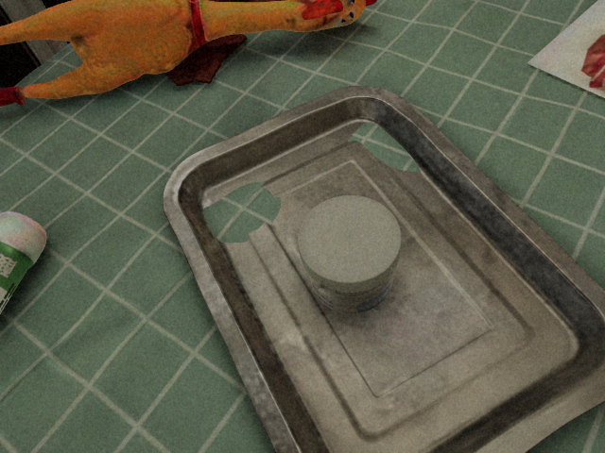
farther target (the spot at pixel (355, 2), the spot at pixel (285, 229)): the spot at pixel (355, 2)
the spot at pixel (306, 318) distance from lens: 27.2cm
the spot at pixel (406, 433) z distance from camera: 23.3cm
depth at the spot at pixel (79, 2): 35.8cm
